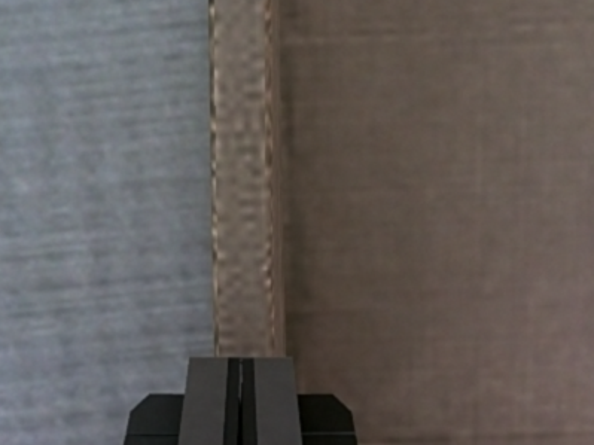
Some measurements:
Given the point at x=177, y=410 and the point at x=520, y=88, the farther one from the lens is the point at x=520, y=88.
In this image, the depth of the point at x=411, y=299 is roughly 36.0 centimeters.
Measured from the camera, the point at x=140, y=252 is 35.6 centimeters away.
